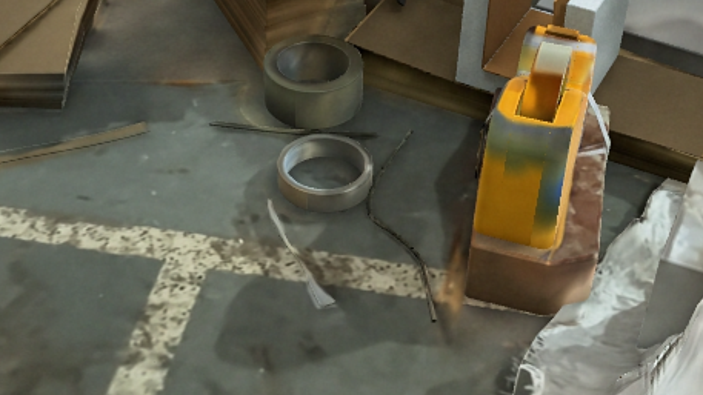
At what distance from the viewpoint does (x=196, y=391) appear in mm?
950

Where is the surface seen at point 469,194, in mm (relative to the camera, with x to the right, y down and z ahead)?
(113, -3, 1137)

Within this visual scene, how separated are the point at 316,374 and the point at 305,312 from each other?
6.9 cm

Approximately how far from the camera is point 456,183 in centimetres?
114.8

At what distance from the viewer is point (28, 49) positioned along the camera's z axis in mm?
1224

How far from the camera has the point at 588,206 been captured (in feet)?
3.39

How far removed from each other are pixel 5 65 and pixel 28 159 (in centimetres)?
11.1

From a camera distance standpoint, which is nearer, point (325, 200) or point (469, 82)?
point (325, 200)

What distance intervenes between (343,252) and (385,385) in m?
0.16

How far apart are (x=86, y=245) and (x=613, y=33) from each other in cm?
55.1

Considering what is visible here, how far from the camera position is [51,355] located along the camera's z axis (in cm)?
97.4

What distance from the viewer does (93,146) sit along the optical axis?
1179 mm

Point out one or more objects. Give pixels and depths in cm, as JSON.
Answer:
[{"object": "brown rectangular block", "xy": [557, 271], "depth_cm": 98.6}, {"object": "clear tape roll", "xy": [362, 189], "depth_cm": 111.5}, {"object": "yellow tape dispenser", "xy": [516, 208], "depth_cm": 97.0}, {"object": "brown cardboard", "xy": [660, 120], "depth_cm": 116.5}]

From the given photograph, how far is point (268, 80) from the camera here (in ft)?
3.93

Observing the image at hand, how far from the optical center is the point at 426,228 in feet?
3.61

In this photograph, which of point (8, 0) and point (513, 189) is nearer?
point (513, 189)

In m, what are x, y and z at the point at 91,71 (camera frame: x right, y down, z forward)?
(-0.280, -0.136, 1.274)
